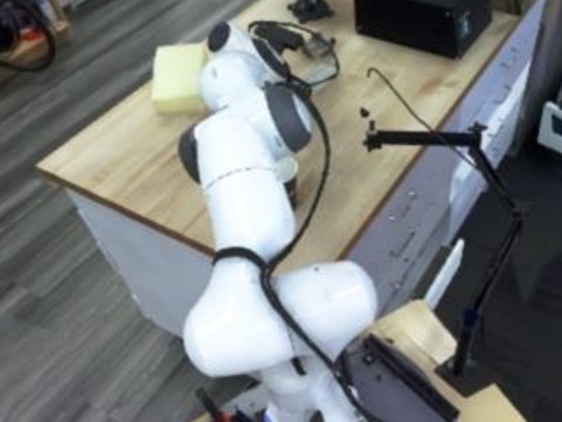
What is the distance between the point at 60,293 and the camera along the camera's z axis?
2335 millimetres

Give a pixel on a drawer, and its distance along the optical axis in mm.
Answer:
(477, 100), 1643 mm

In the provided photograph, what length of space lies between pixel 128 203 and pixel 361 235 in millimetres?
545

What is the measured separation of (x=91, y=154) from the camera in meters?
1.48

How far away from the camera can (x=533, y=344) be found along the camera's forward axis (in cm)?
182.6

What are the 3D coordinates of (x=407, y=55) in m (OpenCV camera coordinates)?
(0.378, -0.458, 1.615)

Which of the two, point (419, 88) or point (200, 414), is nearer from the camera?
point (419, 88)

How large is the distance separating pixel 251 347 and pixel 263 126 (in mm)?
348

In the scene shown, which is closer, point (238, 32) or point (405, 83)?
point (238, 32)

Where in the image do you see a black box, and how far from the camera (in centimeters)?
(386, 9), 160.1 centimeters

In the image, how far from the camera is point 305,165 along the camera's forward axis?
134.4 cm

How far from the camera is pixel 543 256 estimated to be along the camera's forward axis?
208.1 centimetres

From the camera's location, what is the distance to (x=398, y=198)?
4.410ft

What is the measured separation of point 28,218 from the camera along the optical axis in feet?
8.76

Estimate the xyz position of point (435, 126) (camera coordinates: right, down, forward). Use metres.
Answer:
(0.399, -0.216, 1.378)

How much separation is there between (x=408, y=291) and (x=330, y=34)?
848mm

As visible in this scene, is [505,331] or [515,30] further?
[505,331]

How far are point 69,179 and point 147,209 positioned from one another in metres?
0.24

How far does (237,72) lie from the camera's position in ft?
2.98
